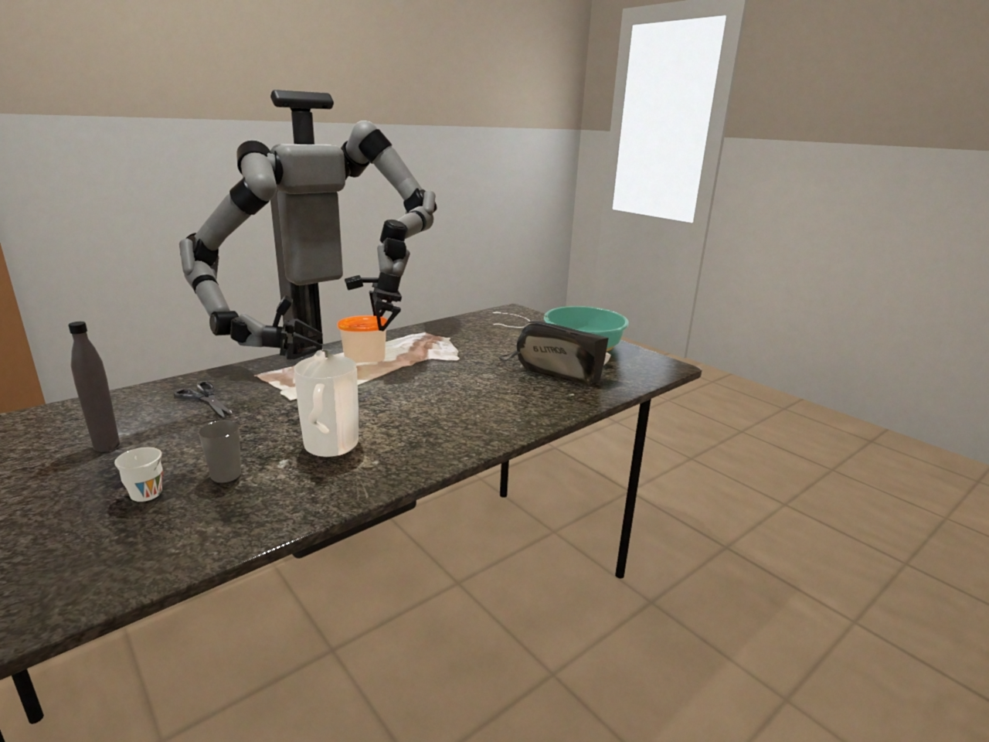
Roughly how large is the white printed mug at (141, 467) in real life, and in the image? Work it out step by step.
Real size ≈ 9.7 cm
Opposite edges: (134, 449), (153, 498)
Size in the image = √((153 − 134)² + (498 − 449)²) = 53 px
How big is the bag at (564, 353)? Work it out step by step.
Real size ≈ 24.6 cm
Opposite edges: (517, 341), (604, 363)
Size in the image = √((604 − 517)² + (363 − 341)²) = 90 px
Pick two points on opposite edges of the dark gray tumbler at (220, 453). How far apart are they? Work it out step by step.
Real size ≈ 11.6 cm
Opposite edges: (217, 421), (224, 482)
Size in the image = √((224 − 217)² + (482 − 421)²) = 61 px
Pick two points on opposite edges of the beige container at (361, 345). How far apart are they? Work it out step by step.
Real size ≈ 11.1 cm
Opposite edges: (343, 346), (385, 346)
Size in the image = 385 − 343 = 42 px
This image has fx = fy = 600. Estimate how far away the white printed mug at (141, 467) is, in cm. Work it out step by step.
Distance from the camera = focal length × real size / size in the image = 600 × 9.7 / 53 = 109.8 cm
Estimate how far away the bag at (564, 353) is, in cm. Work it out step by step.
Distance from the camera = focal length × real size / size in the image = 600 × 24.6 / 90 = 164.0 cm
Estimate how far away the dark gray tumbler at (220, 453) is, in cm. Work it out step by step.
Distance from the camera = focal length × real size / size in the image = 600 × 11.6 / 61 = 114.1 cm
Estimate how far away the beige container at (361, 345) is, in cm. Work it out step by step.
Distance from the camera = focal length × real size / size in the image = 600 × 11.1 / 42 = 158.6 cm
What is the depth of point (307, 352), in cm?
153.2
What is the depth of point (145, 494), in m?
1.065
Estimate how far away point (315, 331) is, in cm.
161.9
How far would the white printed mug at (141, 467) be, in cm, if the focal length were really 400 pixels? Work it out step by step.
Distance from the camera = focal length × real size / size in the image = 400 × 9.7 / 53 = 73.2 cm
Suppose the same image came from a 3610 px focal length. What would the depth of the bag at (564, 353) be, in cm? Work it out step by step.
Distance from the camera = focal length × real size / size in the image = 3610 × 24.6 / 90 = 986.7 cm
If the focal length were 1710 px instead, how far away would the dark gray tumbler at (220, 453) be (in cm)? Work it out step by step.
Distance from the camera = focal length × real size / size in the image = 1710 × 11.6 / 61 = 325.2 cm
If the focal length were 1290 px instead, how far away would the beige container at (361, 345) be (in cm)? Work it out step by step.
Distance from the camera = focal length × real size / size in the image = 1290 × 11.1 / 42 = 340.9 cm
